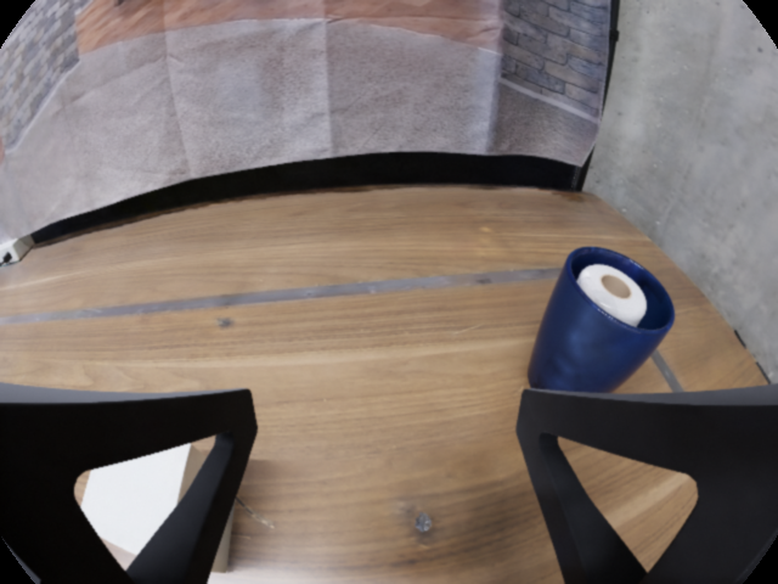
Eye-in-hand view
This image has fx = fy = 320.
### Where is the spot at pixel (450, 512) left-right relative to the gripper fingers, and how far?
right: 38 mm

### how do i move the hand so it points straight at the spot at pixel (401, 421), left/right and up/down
right: 10 mm / down: 74 mm

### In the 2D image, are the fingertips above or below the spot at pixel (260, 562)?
above

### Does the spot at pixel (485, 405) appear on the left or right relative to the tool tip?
right

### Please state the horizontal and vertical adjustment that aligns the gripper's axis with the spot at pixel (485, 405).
right: 72 mm / down: 69 mm

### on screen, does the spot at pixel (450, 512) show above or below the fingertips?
below

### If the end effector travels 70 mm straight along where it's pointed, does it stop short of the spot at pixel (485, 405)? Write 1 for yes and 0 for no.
1

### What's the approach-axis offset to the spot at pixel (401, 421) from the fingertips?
115 mm

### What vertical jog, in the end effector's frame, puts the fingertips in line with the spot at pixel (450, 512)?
down: 110 mm

